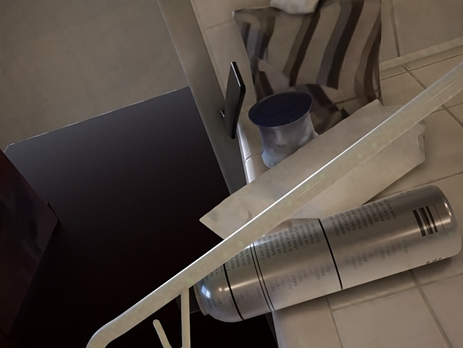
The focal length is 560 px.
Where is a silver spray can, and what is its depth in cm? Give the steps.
Pixel: (304, 268)
Edge pixels: (309, 222), (331, 293)
Apparent span = sqrt((331 - 309)**2 + (293 - 222)**2) = 74 px
True span ~ 5.2 cm
Depth = focal length * true span / apparent span = 560 * 5.2 / 74 = 39.4 cm
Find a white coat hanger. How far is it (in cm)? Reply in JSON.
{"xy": [378, 142], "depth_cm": 19.4}
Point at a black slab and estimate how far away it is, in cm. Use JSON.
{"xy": [231, 106], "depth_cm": 56.7}
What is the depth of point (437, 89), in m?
0.186
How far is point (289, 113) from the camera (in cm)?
51.2
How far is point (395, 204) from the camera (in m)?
0.386
